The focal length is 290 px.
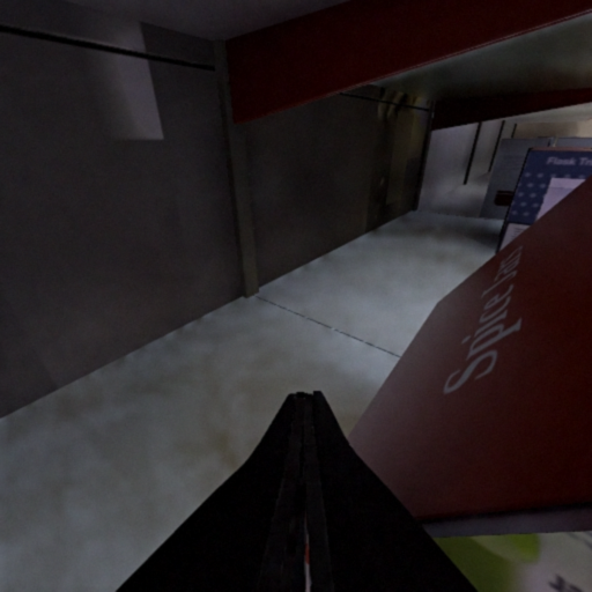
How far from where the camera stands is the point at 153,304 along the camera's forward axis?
39.3 cm

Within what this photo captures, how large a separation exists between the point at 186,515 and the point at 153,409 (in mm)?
119

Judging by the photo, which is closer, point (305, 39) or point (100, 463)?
point (100, 463)

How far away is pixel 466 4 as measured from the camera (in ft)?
0.685

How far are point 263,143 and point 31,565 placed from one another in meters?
0.518

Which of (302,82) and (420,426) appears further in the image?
(302,82)

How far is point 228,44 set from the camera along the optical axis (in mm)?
348

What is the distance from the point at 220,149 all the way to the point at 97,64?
6.06 inches

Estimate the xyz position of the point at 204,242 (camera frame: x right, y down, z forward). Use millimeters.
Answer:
(-137, -80, 427)

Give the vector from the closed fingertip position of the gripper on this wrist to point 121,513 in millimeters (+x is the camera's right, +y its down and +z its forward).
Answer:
(-137, 131, 127)

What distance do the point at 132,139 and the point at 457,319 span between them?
36.5cm

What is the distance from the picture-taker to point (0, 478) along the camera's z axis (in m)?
0.244

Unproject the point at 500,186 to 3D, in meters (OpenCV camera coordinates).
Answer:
(0.678, -0.363, 0.949)

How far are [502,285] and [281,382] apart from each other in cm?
25.4

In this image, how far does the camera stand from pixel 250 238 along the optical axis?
47.9 centimetres

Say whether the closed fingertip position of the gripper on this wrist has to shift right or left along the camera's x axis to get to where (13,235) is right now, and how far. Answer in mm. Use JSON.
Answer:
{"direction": "left", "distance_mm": 265}

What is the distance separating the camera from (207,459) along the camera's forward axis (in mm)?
256

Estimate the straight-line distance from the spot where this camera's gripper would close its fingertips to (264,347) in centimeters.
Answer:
30.6

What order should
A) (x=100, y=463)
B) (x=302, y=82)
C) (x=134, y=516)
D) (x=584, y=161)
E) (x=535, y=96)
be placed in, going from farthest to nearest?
(x=535, y=96), (x=584, y=161), (x=302, y=82), (x=100, y=463), (x=134, y=516)

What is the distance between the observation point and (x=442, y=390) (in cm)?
9.7

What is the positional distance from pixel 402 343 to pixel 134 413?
337 mm

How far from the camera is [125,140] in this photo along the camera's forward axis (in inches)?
12.26

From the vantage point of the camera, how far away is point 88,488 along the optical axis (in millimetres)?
236

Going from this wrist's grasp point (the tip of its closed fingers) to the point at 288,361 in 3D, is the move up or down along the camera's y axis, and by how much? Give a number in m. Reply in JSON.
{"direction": "down", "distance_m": 0.048}

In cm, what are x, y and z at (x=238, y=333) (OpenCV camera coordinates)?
(-8.5, 5.6, 42.2)

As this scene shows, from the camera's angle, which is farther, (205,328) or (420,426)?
(205,328)

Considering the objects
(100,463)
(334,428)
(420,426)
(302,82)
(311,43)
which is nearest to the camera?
(334,428)
